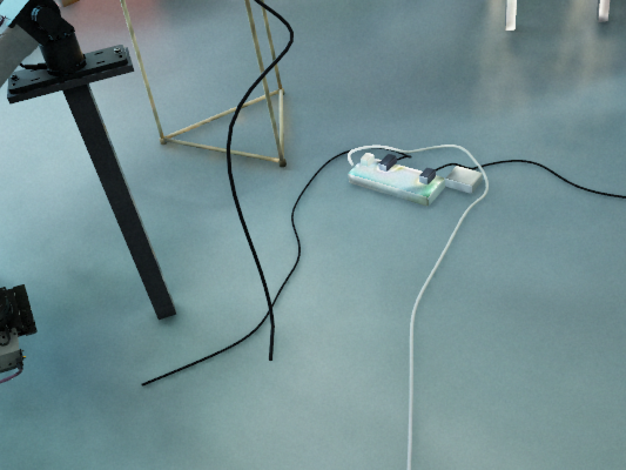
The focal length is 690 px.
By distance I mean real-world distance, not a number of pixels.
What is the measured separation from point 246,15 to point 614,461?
2.255m

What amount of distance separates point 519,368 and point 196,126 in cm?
128.5

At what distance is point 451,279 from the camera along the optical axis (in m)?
1.527

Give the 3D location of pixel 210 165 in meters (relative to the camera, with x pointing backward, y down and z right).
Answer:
(-2.017, -0.204, -0.297)

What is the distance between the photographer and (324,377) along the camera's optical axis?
4.492ft

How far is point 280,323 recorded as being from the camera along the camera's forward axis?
1.498 m

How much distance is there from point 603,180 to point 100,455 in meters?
1.317

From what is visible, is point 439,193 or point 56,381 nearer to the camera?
point 56,381

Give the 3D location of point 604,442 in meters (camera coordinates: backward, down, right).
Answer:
(-1.178, 0.356, 0.500)

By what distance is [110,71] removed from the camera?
117.4cm

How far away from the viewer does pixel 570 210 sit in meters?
1.643

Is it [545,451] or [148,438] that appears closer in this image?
[545,451]

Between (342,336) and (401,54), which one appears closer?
(342,336)

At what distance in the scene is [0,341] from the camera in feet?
4.334

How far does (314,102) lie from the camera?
2211 millimetres

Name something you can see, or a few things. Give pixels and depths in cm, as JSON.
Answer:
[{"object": "white power strip", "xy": [367, 175], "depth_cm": 180.8}]

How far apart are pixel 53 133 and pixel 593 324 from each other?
5.807 feet

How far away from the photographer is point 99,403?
1.401 meters
